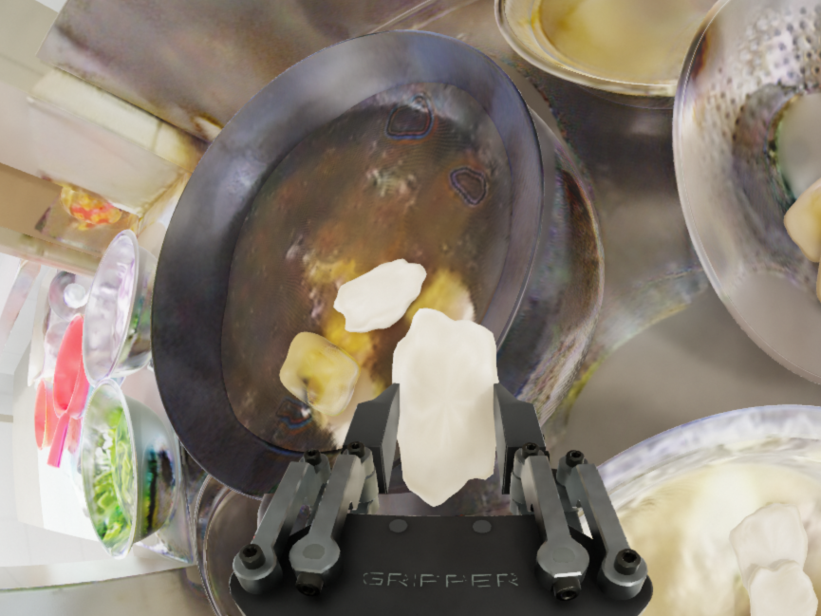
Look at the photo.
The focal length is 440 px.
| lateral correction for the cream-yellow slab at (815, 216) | right |
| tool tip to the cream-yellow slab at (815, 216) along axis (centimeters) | 11.7 |
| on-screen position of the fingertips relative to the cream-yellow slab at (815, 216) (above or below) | below |
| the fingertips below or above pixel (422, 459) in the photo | above |
